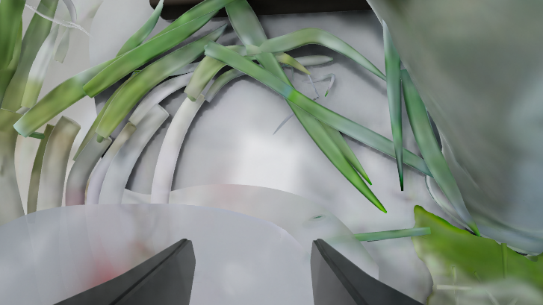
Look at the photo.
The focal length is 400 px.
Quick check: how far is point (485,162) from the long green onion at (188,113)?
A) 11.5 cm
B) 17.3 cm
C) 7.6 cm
B) 17.3 cm
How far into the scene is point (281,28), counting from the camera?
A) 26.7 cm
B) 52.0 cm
A) 26.7 cm
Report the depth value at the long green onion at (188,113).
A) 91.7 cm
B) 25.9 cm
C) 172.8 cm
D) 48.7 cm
B) 25.9 cm
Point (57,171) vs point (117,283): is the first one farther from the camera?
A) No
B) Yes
B) Yes
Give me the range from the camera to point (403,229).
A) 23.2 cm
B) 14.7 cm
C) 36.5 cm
A) 23.2 cm
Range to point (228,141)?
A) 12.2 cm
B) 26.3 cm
B) 26.3 cm
